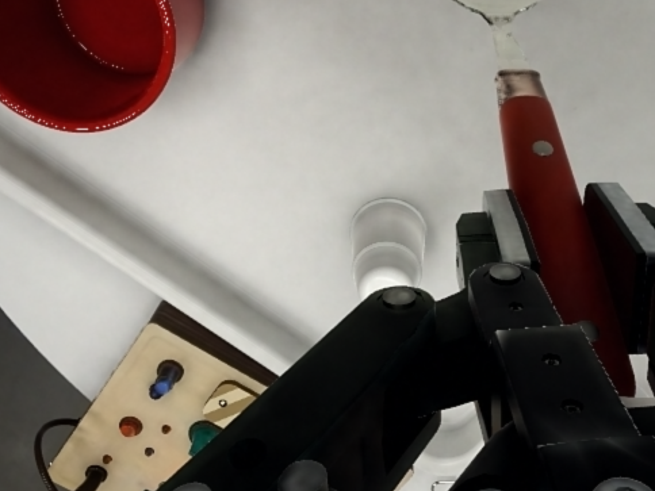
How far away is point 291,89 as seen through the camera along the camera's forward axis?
0.40 m

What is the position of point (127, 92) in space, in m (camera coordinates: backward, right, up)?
(-0.368, -0.097, 0.075)

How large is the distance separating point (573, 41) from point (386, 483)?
12.43 inches

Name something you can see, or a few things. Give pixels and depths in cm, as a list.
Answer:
- red mug (134, 11): 38.6 cm
- small white shaker (382, 234): 38.6 cm

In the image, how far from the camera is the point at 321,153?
41.2cm

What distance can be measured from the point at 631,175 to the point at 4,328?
1.27 m

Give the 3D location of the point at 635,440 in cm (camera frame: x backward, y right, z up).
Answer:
(-7.5, 3.2, -2.0)

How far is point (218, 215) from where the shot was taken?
1.429 ft

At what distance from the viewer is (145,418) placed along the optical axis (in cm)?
47.9

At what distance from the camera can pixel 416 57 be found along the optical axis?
38.2 cm

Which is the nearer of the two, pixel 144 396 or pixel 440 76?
pixel 440 76

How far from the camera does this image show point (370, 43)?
0.38m

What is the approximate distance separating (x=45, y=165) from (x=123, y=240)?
0.06 meters

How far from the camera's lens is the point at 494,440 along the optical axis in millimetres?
92

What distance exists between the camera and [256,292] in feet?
1.50

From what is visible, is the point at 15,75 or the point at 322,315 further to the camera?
the point at 322,315

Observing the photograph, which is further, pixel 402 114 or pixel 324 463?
pixel 402 114

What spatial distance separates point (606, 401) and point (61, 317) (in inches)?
17.65
